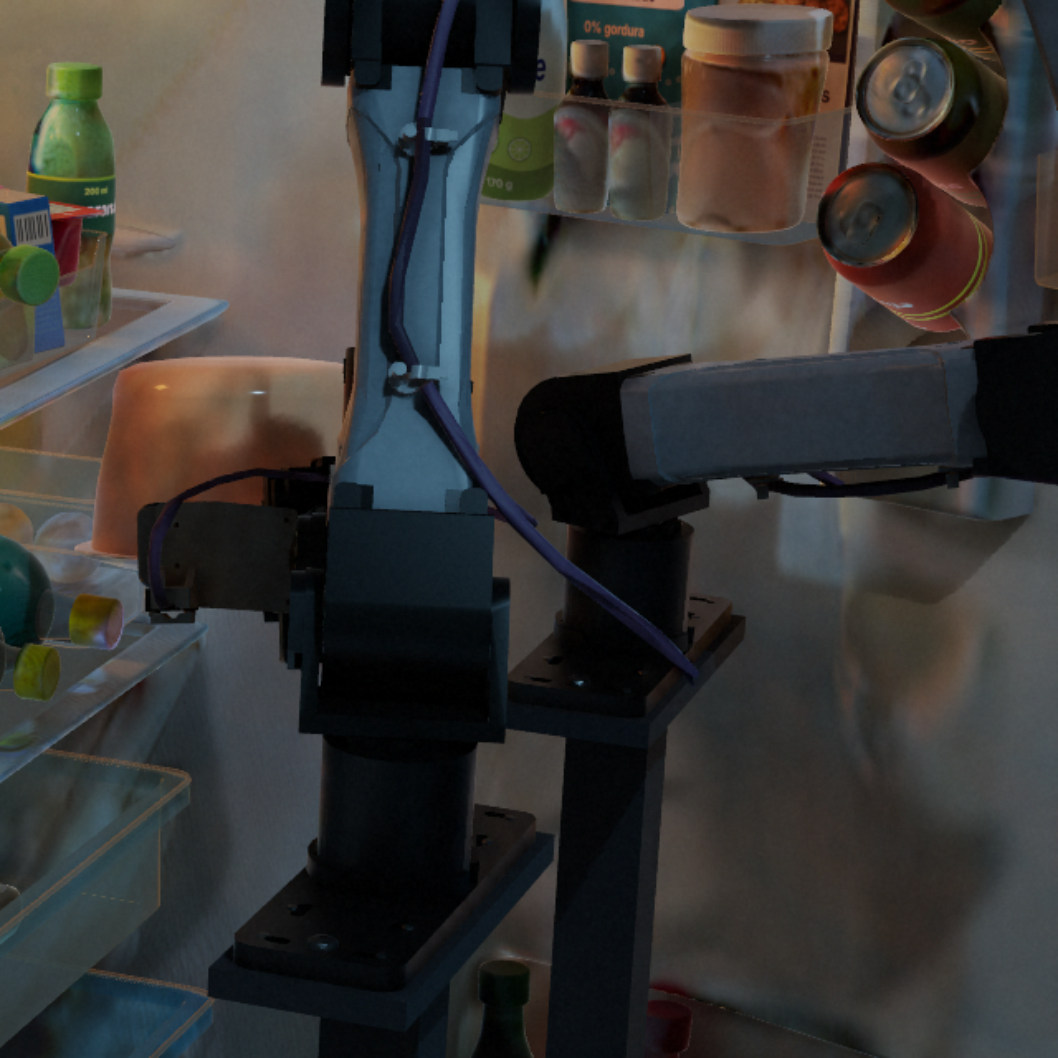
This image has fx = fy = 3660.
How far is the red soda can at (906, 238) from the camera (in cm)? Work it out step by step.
True size ~ 6.5 cm
Endpoints: (868, 294), (940, 190)
Size in the image = sqrt((940 - 868)**2 + (294 - 190)**2) = 126 px
Distance = focal length * true size / size in the image = 3660 * 6.5 / 126 = 188.8 cm
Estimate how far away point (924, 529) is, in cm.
201.9
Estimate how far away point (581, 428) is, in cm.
177.5
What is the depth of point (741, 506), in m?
2.084
